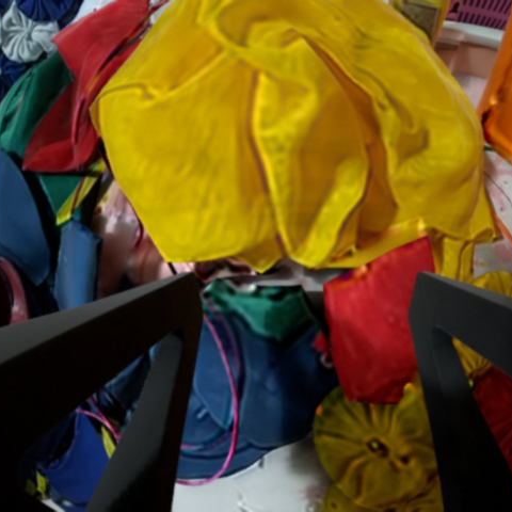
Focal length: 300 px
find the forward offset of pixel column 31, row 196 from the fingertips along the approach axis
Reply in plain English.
Only counting the approach direction, pixel column 31, row 196 is forward of the fingertip plane by 3.9 cm.
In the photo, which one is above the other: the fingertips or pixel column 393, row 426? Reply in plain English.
The fingertips appear above pixel column 393, row 426 in the photo.
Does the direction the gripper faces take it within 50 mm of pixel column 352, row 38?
no
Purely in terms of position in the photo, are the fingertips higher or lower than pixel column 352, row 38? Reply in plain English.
The fingertips are lower in the photo.
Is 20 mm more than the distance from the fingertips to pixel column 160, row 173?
no
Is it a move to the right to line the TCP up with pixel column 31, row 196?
no
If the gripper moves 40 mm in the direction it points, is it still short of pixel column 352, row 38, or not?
yes
